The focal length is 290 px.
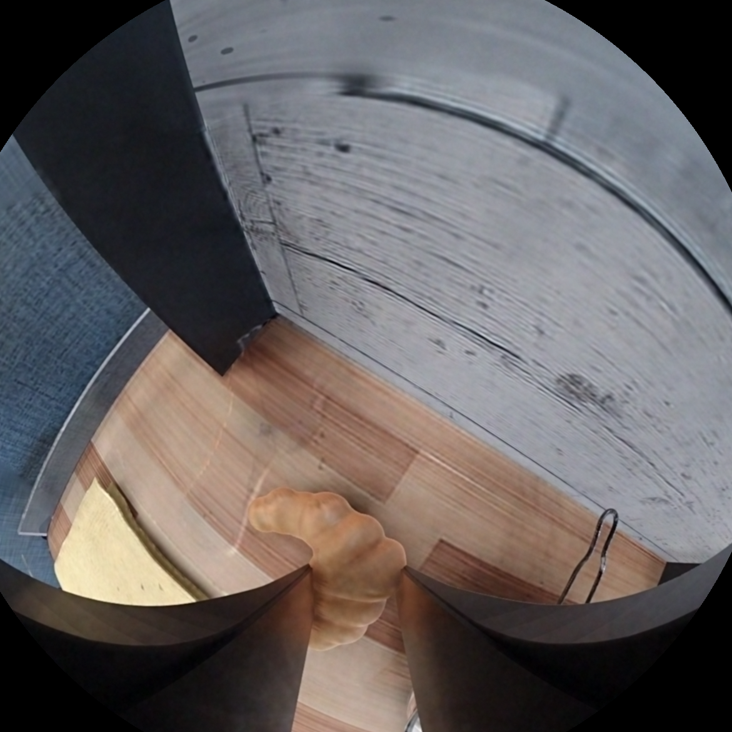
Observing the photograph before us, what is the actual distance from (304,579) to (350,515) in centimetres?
2.6

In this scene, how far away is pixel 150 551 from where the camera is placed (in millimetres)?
94

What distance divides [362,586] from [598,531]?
0.097 meters

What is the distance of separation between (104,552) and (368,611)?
0.490ft

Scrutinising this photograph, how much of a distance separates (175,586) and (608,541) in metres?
0.193

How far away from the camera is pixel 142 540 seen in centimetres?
9.6

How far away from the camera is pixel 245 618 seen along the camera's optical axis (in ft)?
0.092

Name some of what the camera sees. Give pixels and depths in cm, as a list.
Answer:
- silver metal pan (596,536): 7.6 cm
- croissant (359,546): 7.2 cm

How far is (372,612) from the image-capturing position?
66 mm

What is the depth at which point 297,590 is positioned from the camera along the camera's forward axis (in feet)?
0.172

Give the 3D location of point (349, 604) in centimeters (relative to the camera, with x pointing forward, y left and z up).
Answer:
(6.6, 0.4, -7.2)

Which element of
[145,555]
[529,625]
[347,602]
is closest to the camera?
[529,625]

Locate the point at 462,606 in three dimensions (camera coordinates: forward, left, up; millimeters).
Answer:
(35, -17, -40)

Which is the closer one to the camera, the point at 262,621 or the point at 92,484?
the point at 262,621

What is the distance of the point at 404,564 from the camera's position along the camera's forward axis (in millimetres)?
75

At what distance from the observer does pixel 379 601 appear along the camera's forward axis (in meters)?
0.068

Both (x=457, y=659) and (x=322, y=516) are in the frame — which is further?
(x=322, y=516)

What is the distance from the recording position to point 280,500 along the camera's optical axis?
84 mm
